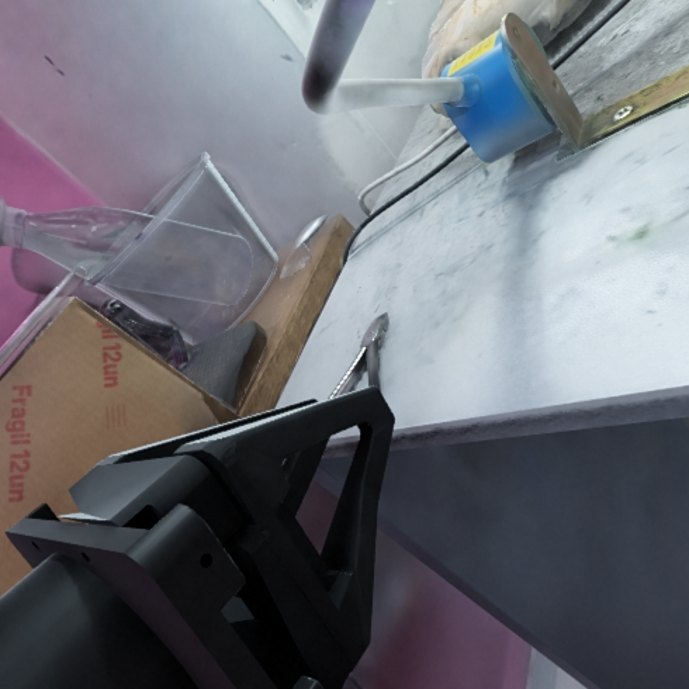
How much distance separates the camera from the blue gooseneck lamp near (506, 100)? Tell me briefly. About 238 mm.
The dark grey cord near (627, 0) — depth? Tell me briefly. Depth: 258 mm.
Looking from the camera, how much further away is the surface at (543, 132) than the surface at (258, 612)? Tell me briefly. Something like 112 mm.
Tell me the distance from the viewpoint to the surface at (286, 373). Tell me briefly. Somewhere near 424 mm.
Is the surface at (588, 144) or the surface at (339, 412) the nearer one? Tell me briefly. Closer: the surface at (339, 412)
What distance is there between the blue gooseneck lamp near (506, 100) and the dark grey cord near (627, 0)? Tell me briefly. My estimate is 78 mm.
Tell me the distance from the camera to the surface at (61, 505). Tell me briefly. 250 mm from the camera.
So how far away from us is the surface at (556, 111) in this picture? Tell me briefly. 240 mm, roughly.
